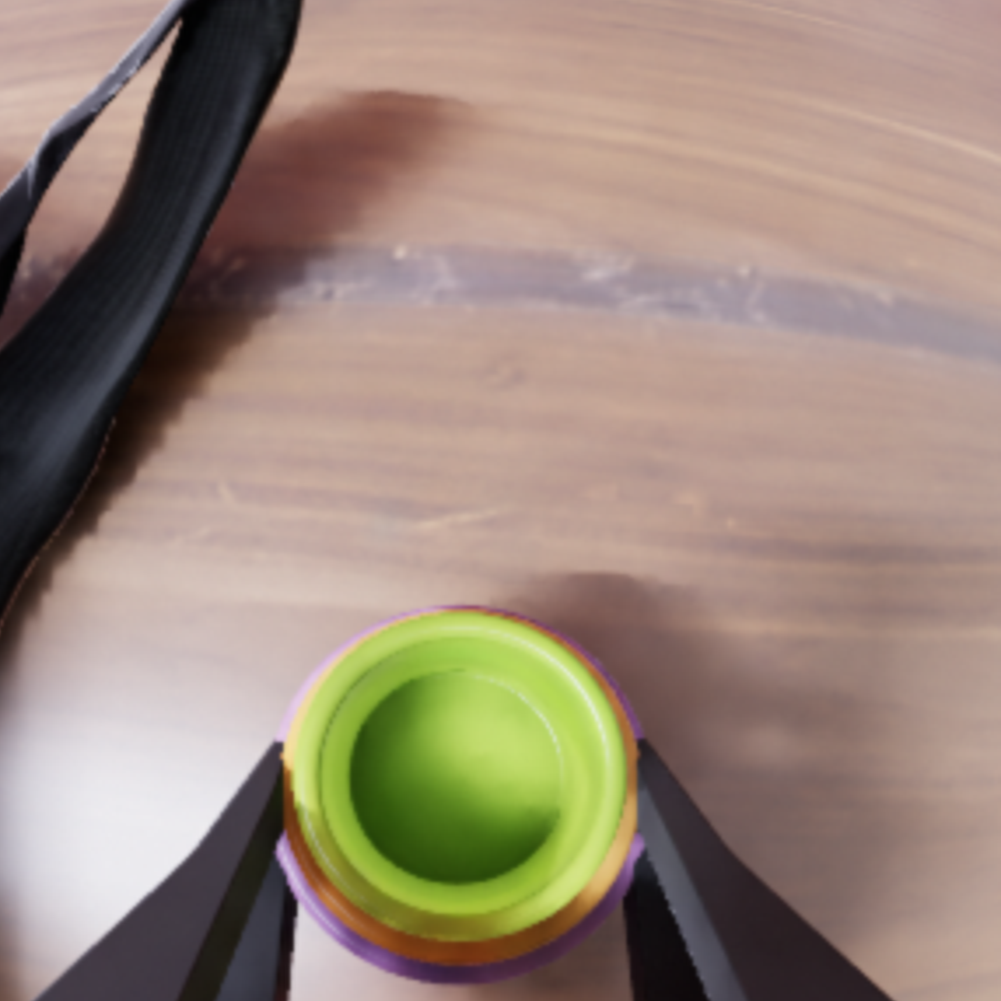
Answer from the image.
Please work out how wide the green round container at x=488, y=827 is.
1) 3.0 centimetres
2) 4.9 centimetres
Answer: 2
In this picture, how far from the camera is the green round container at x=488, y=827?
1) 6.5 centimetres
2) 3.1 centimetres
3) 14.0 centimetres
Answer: 3
